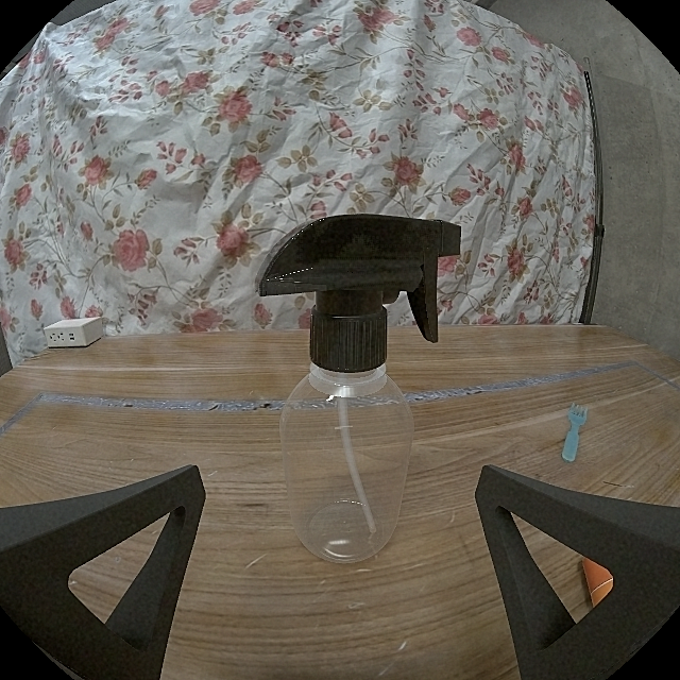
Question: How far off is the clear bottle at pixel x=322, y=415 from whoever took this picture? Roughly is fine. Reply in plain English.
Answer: Somewhere near 11 cm.

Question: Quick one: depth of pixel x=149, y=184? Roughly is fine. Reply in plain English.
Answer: Its depth is about 39 cm.

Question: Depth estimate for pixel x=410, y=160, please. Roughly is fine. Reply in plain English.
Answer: Approximately 48 cm.

